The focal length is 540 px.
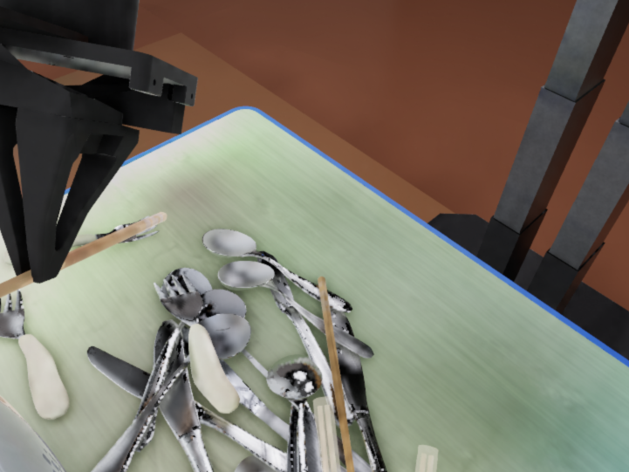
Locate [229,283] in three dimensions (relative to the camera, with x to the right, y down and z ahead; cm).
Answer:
(-7.9, 4.4, 50.2)

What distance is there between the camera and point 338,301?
1.592ft

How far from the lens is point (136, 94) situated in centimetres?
24.4

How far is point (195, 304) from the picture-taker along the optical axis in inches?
18.39

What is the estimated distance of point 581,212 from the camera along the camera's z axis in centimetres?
70.4

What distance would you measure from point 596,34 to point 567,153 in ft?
0.632

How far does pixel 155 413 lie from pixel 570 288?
0.639 metres

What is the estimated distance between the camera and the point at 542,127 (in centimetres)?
68.4

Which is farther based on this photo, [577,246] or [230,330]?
[577,246]

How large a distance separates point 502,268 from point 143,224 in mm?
654

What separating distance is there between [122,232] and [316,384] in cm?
19.4

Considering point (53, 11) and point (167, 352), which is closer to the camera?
point (53, 11)

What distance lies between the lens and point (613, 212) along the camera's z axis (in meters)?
0.686

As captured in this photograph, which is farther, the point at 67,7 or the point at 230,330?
the point at 230,330

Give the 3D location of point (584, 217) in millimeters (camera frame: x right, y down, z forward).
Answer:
(351, -24, 705)

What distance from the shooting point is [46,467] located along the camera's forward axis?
29.8 centimetres

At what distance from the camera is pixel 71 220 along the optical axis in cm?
24.8
